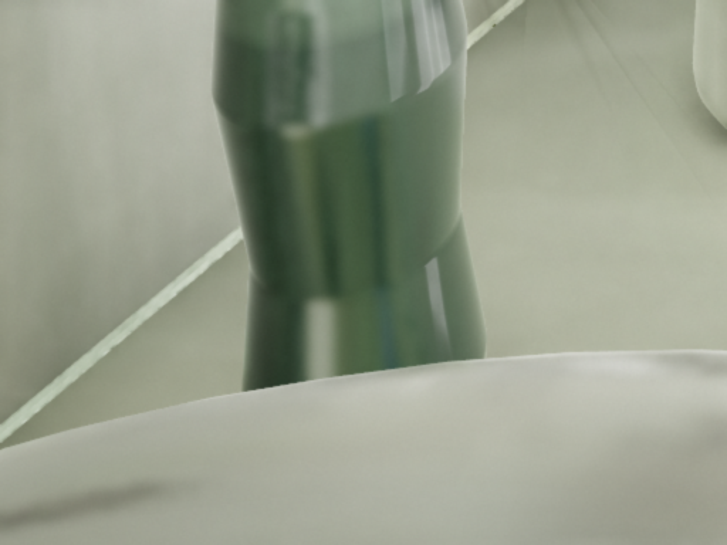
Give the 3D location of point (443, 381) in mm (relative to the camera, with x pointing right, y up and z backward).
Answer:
(6, -9, -164)

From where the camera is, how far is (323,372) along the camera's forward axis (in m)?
0.404

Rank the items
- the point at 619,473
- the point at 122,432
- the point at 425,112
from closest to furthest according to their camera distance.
the point at 619,473 < the point at 122,432 < the point at 425,112

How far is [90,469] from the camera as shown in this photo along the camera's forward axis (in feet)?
0.570

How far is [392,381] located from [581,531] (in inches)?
0.93

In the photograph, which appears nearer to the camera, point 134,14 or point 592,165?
point 134,14

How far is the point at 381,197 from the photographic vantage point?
15.38 inches

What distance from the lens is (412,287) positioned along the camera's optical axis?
0.408 m

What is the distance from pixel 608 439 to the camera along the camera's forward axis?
15.3 cm

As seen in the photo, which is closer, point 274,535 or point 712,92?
point 274,535

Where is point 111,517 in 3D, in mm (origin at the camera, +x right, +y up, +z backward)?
(-21, -20, -169)

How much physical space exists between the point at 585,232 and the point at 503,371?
377mm

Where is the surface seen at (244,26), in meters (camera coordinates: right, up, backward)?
(-0.021, 0.044, -0.371)

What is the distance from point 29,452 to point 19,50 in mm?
272

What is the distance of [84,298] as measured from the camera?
487mm

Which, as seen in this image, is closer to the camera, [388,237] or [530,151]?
[388,237]

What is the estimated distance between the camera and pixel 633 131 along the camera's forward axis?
0.584 m

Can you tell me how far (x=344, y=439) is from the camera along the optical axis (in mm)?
162

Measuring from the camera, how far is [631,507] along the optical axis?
150 mm

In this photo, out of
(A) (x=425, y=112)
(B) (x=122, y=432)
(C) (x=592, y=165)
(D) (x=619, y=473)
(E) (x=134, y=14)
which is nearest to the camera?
(D) (x=619, y=473)

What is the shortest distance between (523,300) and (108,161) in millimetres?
108

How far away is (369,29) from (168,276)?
158 mm

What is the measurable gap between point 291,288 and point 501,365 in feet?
0.768
